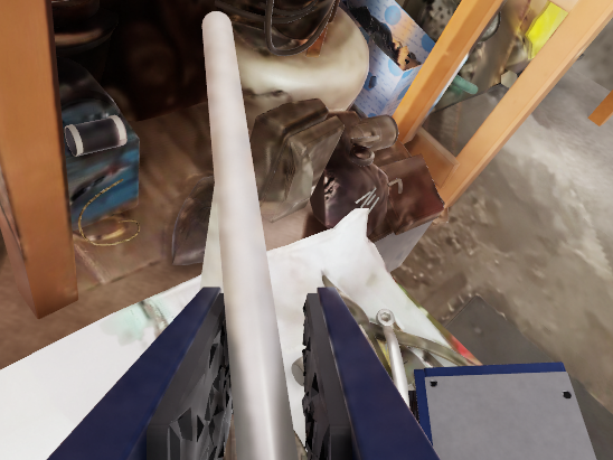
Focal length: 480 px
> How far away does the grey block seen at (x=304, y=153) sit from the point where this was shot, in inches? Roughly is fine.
Approximately 25 in.
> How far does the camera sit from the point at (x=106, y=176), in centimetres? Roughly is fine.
Close to 63 cm.
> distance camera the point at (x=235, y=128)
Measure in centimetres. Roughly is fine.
Roughly 10 cm.
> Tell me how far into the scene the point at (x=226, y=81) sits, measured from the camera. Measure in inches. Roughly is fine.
Close to 4 in.
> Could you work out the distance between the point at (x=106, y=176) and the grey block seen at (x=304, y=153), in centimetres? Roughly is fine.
roughly 27 cm
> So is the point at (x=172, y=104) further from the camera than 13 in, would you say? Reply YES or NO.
YES
